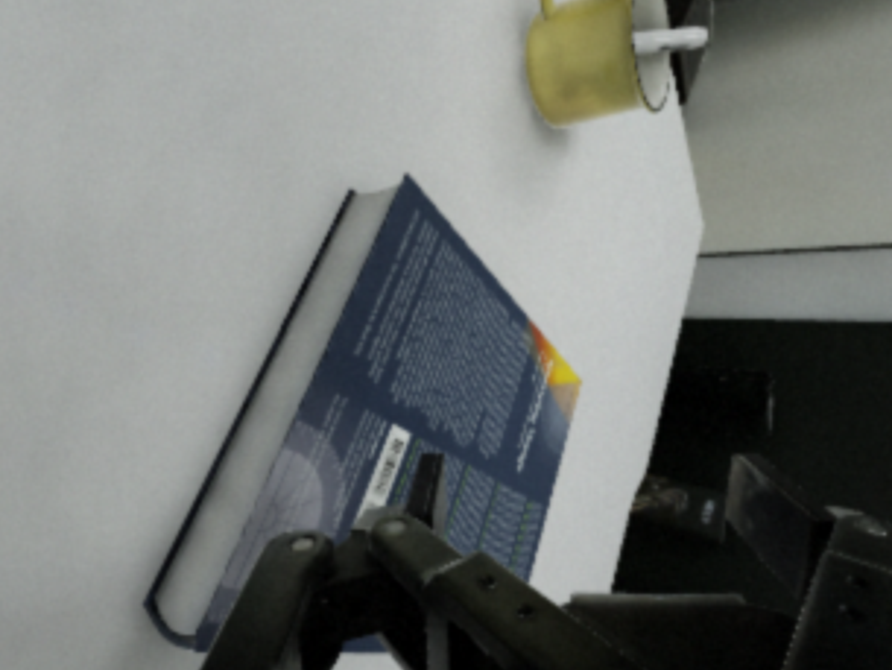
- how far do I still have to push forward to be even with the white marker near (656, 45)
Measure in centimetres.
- about 28.4 centimetres
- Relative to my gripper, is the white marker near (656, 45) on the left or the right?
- right
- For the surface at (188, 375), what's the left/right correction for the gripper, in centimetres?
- 15.0 centimetres left
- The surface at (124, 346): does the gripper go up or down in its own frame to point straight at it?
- up
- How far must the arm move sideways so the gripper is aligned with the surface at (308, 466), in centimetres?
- 10.0 centimetres left
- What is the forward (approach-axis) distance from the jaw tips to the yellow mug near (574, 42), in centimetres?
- about 25.2 centimetres
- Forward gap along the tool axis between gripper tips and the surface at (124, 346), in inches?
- about 0.9 inches
